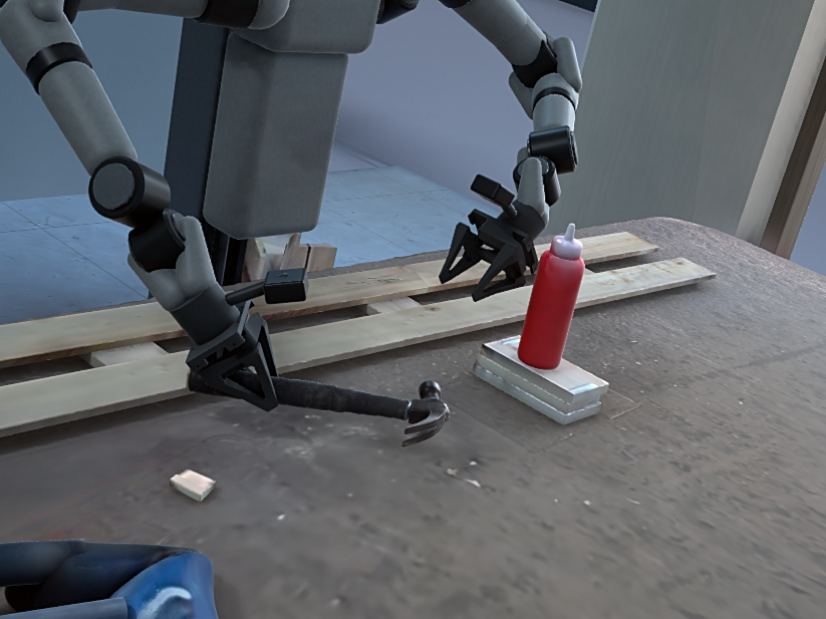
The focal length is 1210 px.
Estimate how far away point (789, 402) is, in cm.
174.0
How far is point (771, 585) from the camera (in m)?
1.26
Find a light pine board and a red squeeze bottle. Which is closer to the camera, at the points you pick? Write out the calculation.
Light pine board: at (133, 387), depth ≈ 128.2 cm
Red squeeze bottle: at (559, 296), depth ≈ 147.6 cm
Depths: 128.2 < 147.6
Closer: light pine board
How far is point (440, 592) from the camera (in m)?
1.12
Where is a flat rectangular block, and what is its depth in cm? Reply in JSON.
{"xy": [545, 397], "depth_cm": 150.5}
